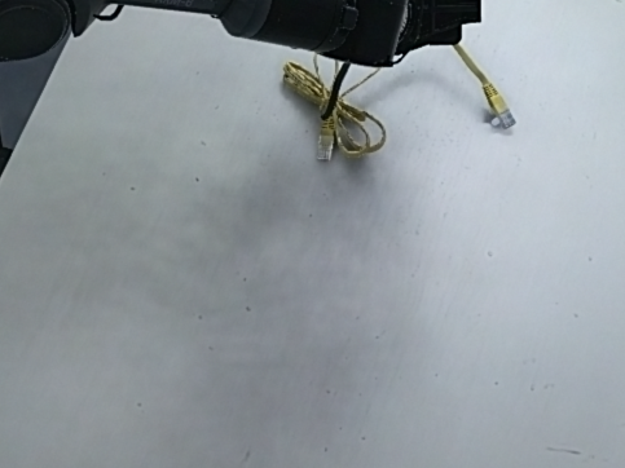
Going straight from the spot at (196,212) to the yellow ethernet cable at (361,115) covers 0.17 m.
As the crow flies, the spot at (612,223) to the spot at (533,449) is 0.22 m.
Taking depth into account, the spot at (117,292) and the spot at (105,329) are 0.04 m apart.
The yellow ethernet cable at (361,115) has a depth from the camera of 1.62 m.
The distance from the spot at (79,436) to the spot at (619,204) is 0.48 m.
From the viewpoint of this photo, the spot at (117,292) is 1.53 m away.
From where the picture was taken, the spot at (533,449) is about 1.45 m away.
